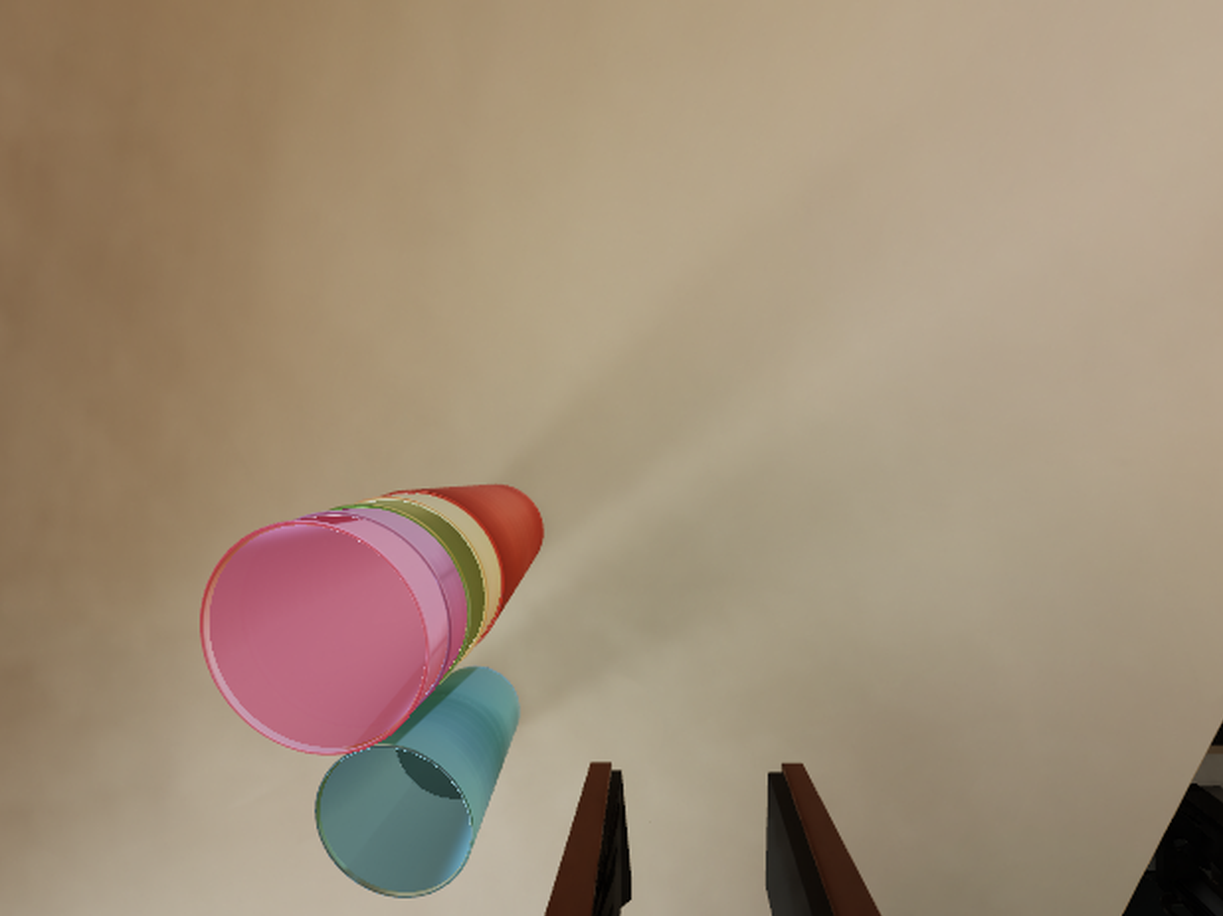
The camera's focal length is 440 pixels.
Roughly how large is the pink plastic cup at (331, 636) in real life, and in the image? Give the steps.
True size ≈ 7.8 cm
Opposite edges: (199, 636), (447, 636)
Size in pixels = 447 − 199 = 248 px
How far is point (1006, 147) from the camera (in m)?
0.228
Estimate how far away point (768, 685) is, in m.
0.267
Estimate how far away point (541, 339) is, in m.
0.258
